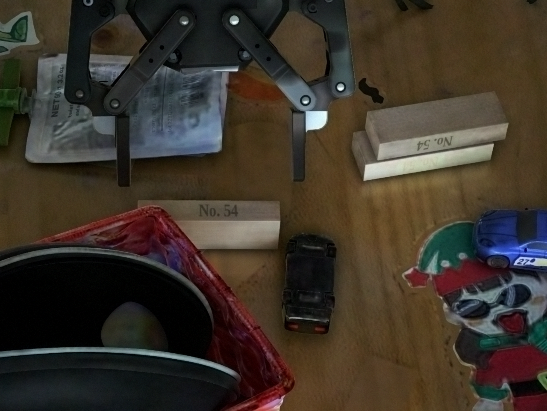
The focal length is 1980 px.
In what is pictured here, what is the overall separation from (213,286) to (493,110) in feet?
0.77

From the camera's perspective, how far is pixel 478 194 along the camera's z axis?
3.634ft

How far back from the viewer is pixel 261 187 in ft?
3.61

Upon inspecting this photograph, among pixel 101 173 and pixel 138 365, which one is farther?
pixel 101 173

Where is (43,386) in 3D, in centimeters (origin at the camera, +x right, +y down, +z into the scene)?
(-9.8, 7.7, 84.7)

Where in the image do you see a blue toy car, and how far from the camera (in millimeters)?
(513, 234), 1066 millimeters

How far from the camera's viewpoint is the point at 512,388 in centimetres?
102.7

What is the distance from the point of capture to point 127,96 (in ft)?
3.38

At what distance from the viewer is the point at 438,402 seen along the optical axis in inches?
40.13

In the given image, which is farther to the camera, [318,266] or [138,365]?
[318,266]

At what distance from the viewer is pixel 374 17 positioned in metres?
1.19

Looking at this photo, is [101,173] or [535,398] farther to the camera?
[101,173]

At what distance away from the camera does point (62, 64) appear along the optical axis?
1141 millimetres

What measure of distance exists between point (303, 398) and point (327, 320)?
0.138 ft

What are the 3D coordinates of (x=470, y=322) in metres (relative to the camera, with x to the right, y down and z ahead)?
(0.105, 0.062, 1.052)

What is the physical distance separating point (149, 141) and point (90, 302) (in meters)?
0.17

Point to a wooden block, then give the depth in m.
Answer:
[428,124], 1.099 m

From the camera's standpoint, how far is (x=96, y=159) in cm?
109.7

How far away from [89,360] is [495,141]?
362mm
